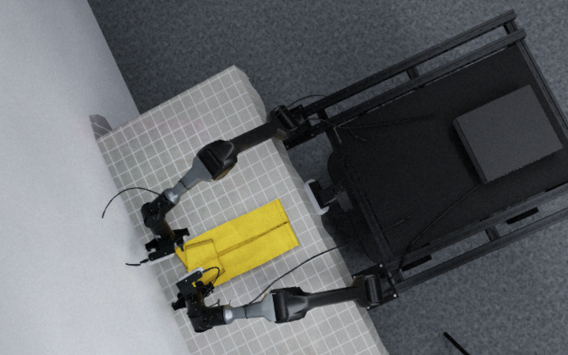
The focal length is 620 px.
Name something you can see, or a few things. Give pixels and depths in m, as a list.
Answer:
- box (508, 128): 1.979 m
- yellow folded cloth (248, 249): 2.093 m

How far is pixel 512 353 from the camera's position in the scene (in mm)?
2647

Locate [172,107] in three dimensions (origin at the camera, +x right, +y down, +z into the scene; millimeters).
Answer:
(-393, -247, 2200)

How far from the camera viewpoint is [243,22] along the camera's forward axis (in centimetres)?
299.5

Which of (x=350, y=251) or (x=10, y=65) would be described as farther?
(x=350, y=251)

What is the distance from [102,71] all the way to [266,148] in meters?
1.029

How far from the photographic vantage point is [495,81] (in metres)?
2.071

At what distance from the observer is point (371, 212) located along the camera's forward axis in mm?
2084

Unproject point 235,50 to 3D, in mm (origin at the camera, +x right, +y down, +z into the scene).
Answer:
(-232, -603, 2984)

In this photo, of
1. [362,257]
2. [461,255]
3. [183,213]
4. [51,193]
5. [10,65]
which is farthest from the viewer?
[362,257]

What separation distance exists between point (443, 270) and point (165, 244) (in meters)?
0.886

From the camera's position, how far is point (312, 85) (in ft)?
9.549

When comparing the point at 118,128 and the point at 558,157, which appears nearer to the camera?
the point at 558,157

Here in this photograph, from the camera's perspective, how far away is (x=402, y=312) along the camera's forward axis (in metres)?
2.731

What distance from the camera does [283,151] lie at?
227.2 centimetres

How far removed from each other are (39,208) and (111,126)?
943 mm

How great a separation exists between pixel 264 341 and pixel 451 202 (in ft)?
2.509

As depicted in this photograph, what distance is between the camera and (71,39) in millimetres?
2550
